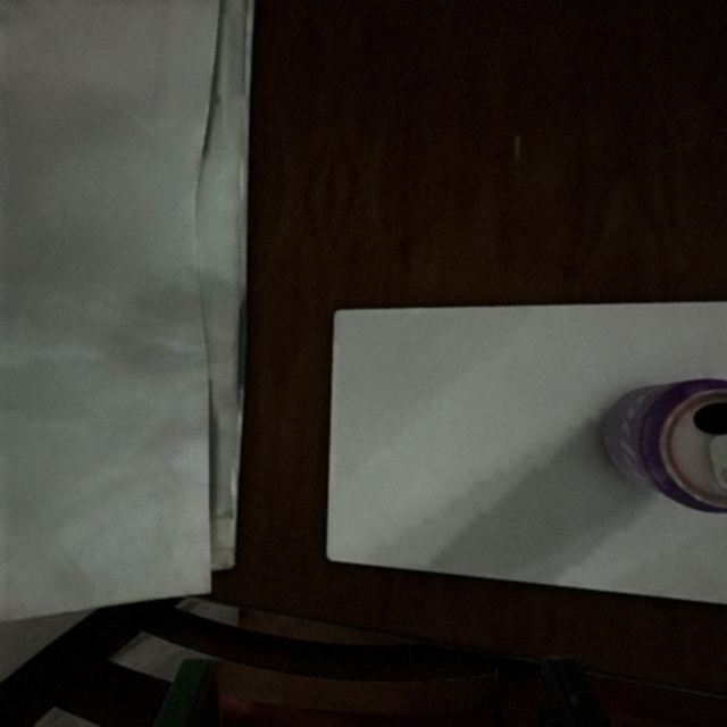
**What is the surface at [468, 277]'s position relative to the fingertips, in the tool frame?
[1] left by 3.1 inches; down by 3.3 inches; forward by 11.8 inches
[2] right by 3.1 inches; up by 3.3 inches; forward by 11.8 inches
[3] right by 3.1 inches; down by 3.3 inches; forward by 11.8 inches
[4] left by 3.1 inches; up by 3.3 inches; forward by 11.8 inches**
[2]

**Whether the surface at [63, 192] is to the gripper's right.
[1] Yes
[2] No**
[2]

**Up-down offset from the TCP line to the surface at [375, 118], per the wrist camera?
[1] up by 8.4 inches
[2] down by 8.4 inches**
[1]

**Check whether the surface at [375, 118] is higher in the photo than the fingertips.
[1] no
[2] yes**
[2]

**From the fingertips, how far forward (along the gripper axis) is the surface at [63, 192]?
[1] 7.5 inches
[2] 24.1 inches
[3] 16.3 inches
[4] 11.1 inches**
[4]

